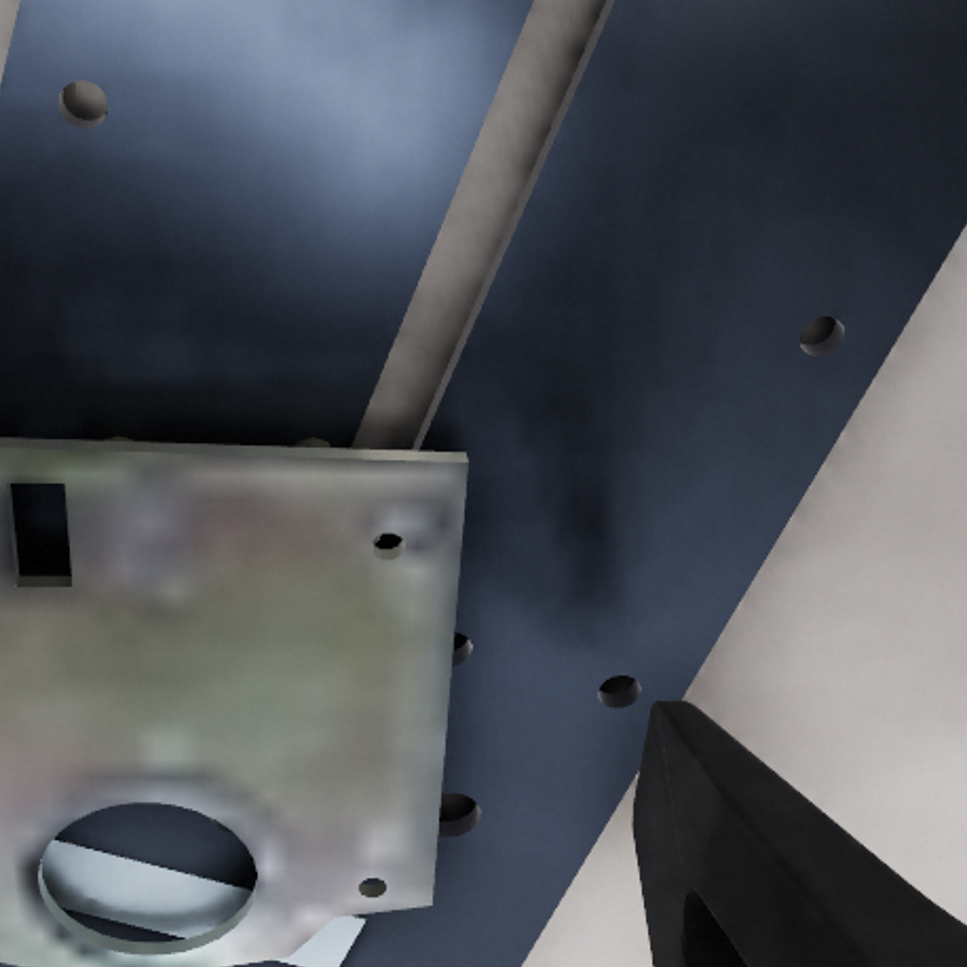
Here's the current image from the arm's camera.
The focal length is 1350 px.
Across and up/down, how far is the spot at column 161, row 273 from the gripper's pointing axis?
You'd move 0.3 inches left and 1.6 inches up.
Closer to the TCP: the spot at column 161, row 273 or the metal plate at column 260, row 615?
Should be the metal plate at column 260, row 615.
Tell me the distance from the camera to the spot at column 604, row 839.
I'd estimate 5.6 inches.
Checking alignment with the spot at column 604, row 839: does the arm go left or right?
Right.
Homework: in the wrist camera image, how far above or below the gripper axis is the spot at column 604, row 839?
That's 1.1 inches down, gripper frame.
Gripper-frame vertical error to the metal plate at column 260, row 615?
The gripper should go 0.4 inches up.
